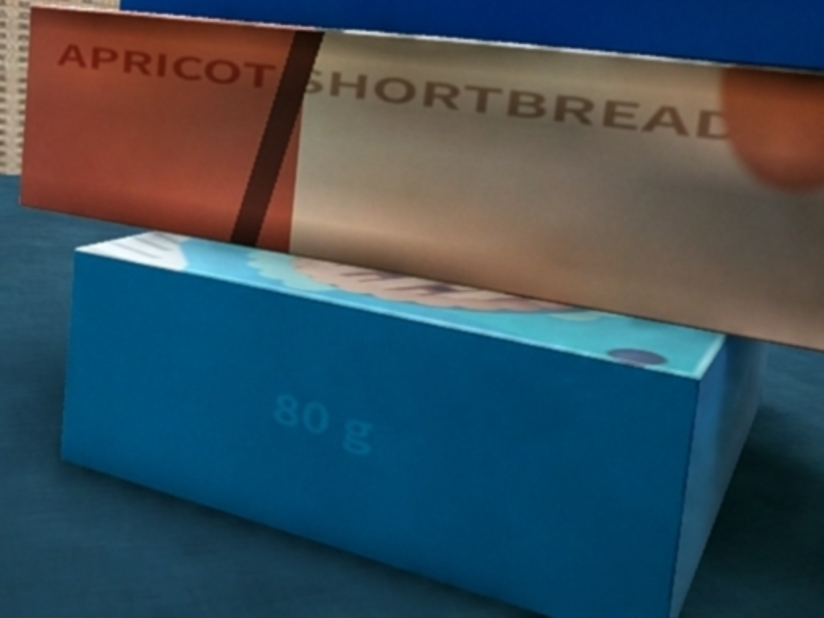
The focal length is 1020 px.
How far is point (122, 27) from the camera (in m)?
0.243
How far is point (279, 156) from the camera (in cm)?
22.9
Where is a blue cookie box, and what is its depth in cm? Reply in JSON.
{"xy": [527, 405], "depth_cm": 17.9}
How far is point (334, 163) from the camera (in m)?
0.224
